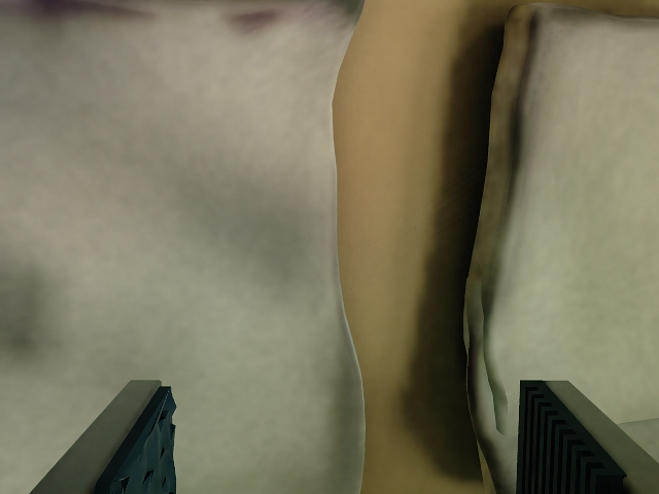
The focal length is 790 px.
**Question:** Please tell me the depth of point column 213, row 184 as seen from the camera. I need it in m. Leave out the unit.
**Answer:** 0.171

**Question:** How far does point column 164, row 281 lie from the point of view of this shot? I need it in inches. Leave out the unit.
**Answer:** 6.9

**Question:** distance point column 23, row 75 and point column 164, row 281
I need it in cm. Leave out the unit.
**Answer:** 5.2

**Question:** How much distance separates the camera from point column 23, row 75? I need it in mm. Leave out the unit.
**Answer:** 149

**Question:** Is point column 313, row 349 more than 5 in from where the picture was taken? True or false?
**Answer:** true

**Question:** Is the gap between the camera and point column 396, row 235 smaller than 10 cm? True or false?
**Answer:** false

